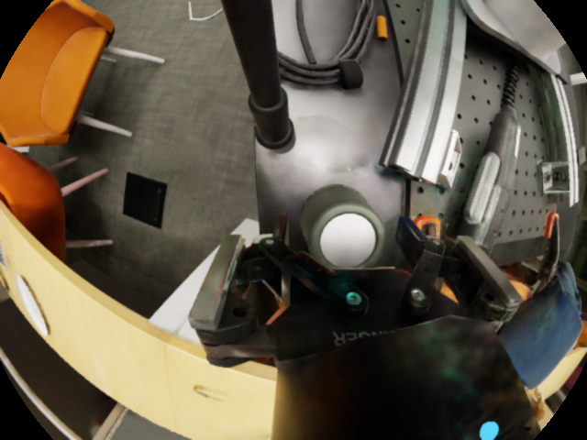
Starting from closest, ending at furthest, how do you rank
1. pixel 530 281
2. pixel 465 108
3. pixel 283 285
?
pixel 283 285, pixel 465 108, pixel 530 281

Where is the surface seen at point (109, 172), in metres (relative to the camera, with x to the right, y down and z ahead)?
(-1.064, -0.273, 0.973)

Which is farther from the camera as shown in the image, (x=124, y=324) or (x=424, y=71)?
(x=124, y=324)

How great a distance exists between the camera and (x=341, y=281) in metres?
0.083

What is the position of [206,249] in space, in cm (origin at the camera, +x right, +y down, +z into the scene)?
(-42.5, 14.6, 103.9)

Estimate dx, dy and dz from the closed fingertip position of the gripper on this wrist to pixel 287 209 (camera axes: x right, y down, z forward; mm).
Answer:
(-43, -10, 34)

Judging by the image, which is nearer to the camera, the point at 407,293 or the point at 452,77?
the point at 407,293

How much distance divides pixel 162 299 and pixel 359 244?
4.319 ft

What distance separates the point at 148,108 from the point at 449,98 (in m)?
1.259

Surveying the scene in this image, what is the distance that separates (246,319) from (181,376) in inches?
14.07

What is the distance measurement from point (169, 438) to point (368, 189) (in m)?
0.825

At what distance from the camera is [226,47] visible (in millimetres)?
819

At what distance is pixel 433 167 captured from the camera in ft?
0.464

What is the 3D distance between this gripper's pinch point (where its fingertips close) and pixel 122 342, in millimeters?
421

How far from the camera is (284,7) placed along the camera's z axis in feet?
0.517

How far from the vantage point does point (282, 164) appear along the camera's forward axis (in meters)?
0.196

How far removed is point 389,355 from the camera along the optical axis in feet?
0.118

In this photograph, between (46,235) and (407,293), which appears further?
(46,235)

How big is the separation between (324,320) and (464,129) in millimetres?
226

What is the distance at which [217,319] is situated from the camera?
0.221 ft

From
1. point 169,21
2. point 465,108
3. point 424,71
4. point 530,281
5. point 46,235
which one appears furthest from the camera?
point 169,21

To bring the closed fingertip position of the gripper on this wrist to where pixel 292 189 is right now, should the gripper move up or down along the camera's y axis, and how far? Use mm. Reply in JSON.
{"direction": "up", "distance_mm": 28}

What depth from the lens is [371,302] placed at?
0.079 m

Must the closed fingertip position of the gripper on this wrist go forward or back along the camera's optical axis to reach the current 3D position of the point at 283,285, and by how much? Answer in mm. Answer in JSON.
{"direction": "back", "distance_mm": 67}

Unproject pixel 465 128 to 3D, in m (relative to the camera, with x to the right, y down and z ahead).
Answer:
(0.174, -0.092, 0.167)

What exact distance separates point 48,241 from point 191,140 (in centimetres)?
82.1

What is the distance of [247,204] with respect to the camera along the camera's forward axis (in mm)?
983
